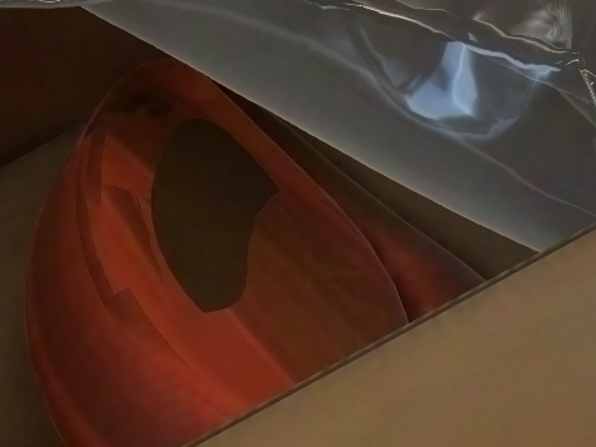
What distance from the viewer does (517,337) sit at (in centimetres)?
34.5

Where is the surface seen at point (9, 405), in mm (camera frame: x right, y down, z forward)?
(-62, 39, 644)

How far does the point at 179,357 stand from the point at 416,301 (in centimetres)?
7.9

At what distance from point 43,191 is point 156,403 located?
0.408 feet

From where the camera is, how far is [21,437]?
0.640 meters

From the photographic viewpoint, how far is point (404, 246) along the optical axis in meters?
0.623

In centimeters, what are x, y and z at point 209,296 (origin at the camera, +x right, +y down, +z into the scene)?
(-1.7, 1.4, 57.1)

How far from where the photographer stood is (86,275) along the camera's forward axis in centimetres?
57.1

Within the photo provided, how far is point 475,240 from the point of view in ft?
2.158

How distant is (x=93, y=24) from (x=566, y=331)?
31.8 cm

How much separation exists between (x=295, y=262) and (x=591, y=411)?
0.892 feet

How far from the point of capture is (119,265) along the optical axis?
0.567m

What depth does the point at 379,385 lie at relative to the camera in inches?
13.69

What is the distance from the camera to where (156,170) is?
23.67 inches

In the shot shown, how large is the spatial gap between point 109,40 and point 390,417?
0.323m

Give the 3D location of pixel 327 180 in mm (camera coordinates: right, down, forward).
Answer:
(6, -9, 639)

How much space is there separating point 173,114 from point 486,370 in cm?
29.4

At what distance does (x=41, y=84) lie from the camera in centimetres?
65.4
